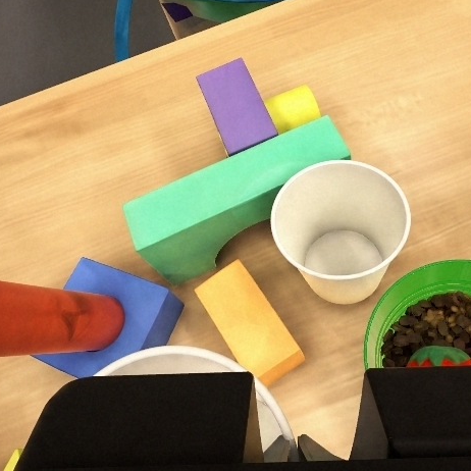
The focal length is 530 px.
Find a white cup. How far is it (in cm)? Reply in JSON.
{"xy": [333, 240], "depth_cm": 39.0}
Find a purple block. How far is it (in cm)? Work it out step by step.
Position in the image: (240, 100)
Opposite edges: (212, 116), (260, 96)
Size in the image = √((260 − 212)² + (116 − 96)²) = 52 px
True size ≈ 3.7 cm
Distance from the camera = focal length × true size ÷ size in the image = 530 × 3.7 ÷ 52 = 37.7 cm
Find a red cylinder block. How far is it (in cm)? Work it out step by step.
Position in the image: (27, 325)
Opposite edges: (35, 285), (35, 354)
Size in the image = 354 − 285 = 69 px
True size ≈ 3.6 cm
Distance from the camera = focal length × true size ÷ size in the image = 530 × 3.6 ÷ 69 = 27.7 cm
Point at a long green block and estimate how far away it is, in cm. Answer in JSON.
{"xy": [178, 249], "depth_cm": 35.5}
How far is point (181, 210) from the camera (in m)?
0.342
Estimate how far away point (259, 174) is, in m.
0.344
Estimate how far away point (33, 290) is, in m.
0.273
